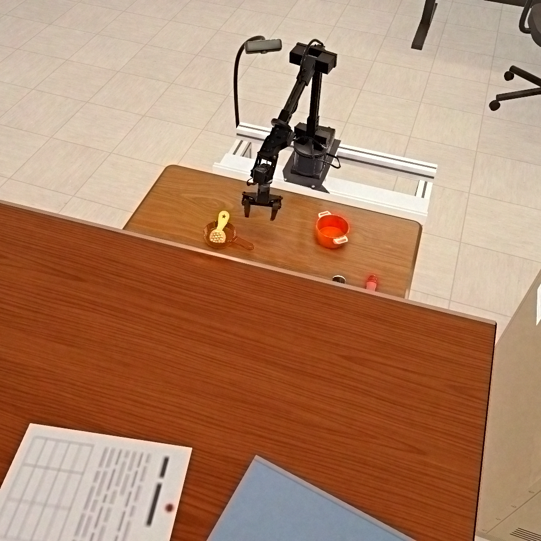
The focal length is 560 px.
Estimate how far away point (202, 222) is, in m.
1.513
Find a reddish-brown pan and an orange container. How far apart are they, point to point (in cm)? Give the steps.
Reddish-brown pan: pixel (229, 230), depth ≈ 149.3 cm
Orange container: pixel (333, 226), depth ≈ 151.0 cm
Gap in the image plane ≈ 27.7 cm
Depth gap = 151.0 - 149.3 = 1.7 cm
Straight-line distance = √(gap in the image plane² + depth gap²) = √(27.7² + 1.7²) = 27.8 cm
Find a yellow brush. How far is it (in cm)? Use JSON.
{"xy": [218, 231], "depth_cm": 144.0}
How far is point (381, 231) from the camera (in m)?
1.510
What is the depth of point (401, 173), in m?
1.712
